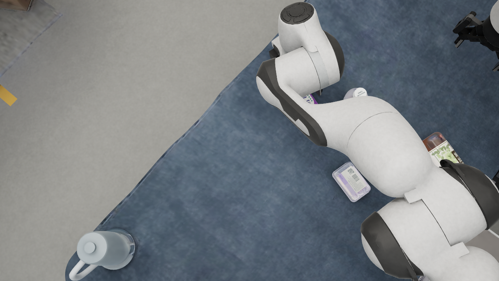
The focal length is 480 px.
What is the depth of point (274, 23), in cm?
218.8
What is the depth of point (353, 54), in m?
1.351
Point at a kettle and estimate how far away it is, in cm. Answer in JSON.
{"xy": [110, 251], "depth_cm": 107.5}
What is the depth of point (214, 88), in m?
2.118
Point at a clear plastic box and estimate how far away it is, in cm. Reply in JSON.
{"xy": [351, 184], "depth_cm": 123.9}
